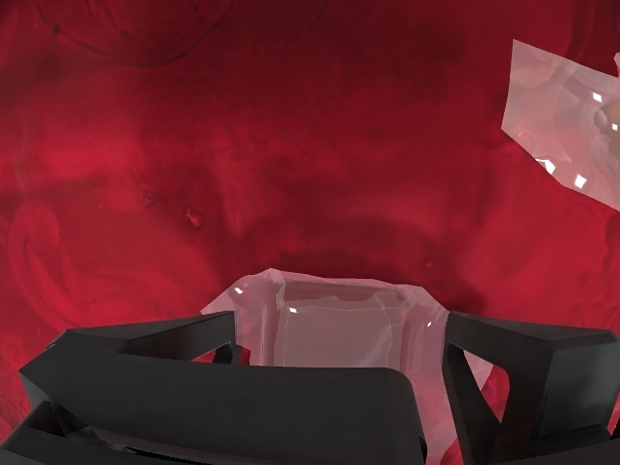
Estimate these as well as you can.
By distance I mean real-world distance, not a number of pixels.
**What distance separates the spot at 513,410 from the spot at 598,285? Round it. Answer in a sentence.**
The 3D distance between the spot at 513,410 and the spot at 598,285 comes to 10 centimetres.

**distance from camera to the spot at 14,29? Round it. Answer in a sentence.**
The range from the camera to the spot at 14,29 is 13 centimetres.

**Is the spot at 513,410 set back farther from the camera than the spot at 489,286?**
no

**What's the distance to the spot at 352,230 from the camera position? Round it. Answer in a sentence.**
The spot at 352,230 appears at a camera distance of 14 centimetres.

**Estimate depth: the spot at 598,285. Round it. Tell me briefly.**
The scene depth at the spot at 598,285 is 14 centimetres.

